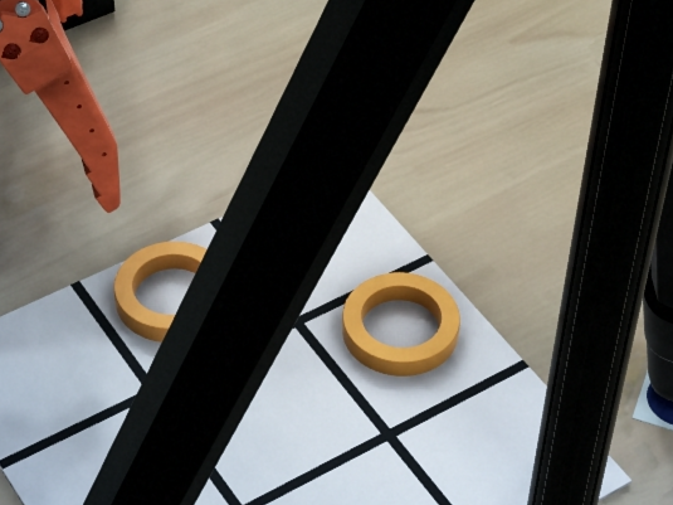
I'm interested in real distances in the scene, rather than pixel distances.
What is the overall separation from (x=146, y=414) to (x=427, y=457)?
0.212 meters

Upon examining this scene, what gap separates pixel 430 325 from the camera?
662mm

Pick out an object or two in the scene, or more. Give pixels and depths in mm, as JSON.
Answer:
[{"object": "orange circle", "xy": [131, 307], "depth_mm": 653}]

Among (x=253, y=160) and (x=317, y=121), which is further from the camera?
(x=253, y=160)

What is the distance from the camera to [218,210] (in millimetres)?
701

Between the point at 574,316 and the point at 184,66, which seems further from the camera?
the point at 184,66

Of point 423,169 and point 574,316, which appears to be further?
point 423,169

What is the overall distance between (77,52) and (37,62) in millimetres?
196

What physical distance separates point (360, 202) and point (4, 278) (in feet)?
1.076

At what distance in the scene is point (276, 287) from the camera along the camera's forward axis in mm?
386

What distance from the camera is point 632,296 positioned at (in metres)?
0.399

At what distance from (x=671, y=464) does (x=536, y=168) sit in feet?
0.476

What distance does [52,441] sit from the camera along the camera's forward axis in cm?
62.4

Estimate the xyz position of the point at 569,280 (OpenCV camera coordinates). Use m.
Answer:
(0.051, 0.006, 0.402)

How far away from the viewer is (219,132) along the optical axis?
2.394 feet

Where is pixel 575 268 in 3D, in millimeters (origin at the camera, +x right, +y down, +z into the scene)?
(52, 4, 398)

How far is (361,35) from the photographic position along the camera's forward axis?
13.35 inches

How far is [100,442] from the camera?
0.624m
